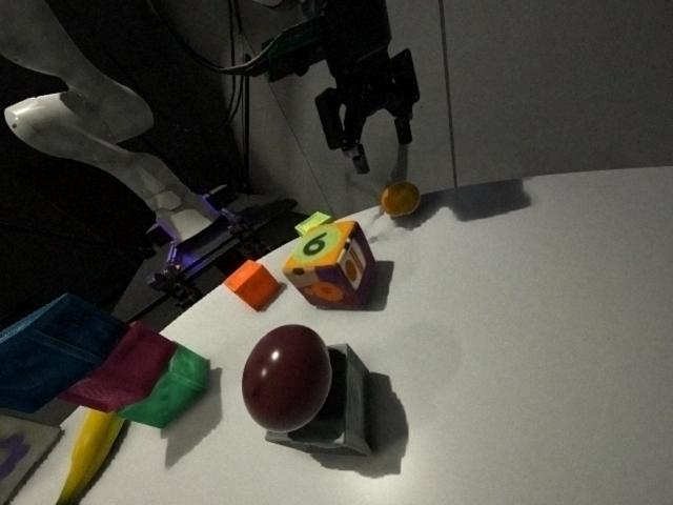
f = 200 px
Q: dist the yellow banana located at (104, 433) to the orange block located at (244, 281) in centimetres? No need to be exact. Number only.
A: 22
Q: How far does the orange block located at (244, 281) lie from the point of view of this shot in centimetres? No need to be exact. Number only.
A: 28
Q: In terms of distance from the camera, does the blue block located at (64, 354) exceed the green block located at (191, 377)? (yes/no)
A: no
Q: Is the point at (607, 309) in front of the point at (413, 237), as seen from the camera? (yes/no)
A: yes
